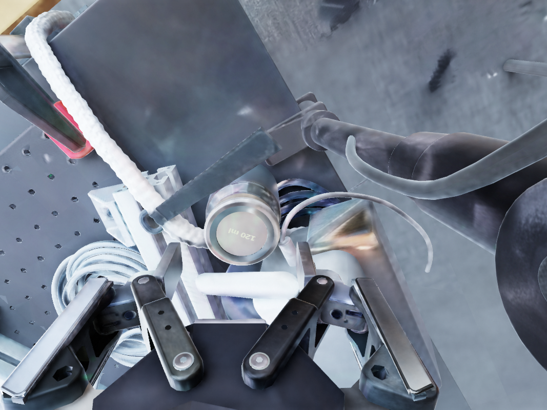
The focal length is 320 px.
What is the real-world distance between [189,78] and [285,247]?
0.489 feet

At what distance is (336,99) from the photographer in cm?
102.5

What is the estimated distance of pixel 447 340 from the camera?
1533mm

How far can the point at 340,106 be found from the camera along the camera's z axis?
3.399 feet

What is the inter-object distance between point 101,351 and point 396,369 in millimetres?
122

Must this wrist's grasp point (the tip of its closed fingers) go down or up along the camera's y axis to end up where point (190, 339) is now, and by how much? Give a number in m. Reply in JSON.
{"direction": "down", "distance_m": 0.021}

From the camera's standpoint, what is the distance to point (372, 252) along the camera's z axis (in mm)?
232

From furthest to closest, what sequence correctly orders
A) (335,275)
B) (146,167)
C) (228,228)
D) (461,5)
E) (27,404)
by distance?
1. (461,5)
2. (146,167)
3. (228,228)
4. (335,275)
5. (27,404)

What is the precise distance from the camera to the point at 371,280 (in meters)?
0.151

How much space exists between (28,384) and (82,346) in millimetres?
30

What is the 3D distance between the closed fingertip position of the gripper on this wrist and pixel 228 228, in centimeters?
2.1

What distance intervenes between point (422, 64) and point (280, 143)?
93.0 cm

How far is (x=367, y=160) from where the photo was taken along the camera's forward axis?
0.463ft

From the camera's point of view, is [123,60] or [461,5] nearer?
[123,60]

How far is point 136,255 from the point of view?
0.279 metres

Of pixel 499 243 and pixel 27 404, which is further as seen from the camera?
pixel 27 404

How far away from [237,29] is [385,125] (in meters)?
0.932

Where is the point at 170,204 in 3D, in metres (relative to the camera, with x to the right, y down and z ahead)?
(-0.067, 0.000, 0.206)

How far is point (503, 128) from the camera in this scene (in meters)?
1.088

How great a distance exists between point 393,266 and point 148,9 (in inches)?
10.21

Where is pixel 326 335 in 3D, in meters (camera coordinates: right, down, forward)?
(0.038, 0.095, 0.234)

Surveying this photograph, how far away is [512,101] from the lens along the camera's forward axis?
1.050m

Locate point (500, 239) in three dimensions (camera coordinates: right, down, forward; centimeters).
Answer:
(4.3, 0.7, 6.4)

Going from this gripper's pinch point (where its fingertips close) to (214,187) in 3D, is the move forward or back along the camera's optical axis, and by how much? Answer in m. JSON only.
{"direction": "back", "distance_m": 0.031}

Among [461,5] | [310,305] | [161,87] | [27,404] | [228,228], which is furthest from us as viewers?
[461,5]

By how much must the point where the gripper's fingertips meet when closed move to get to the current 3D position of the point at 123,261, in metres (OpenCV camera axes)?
(-0.109, 0.021, 0.069)
